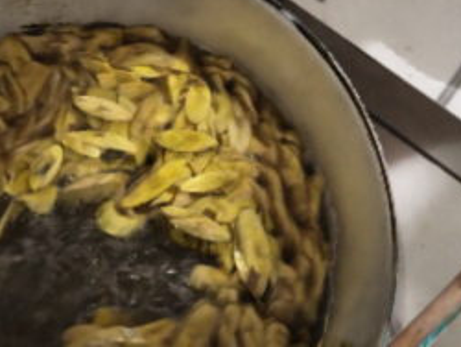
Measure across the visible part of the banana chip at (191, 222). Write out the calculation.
True size ≈ 6.9 cm
Edges: (160, 210), (230, 238)
Size in pixels = sqrt((230 - 160)^2 + (238 - 210)^2) = 75 px
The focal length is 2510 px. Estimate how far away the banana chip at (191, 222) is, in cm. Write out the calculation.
Depth = focal length * true size / size in pixels = 2510 * 6.9 / 75 = 230.9 cm
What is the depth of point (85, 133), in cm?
229.5
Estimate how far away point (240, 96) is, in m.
2.32
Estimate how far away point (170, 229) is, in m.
2.28
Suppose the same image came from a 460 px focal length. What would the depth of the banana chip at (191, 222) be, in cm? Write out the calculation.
Depth = focal length * true size / size in pixels = 460 * 6.9 / 75 = 42.3 cm
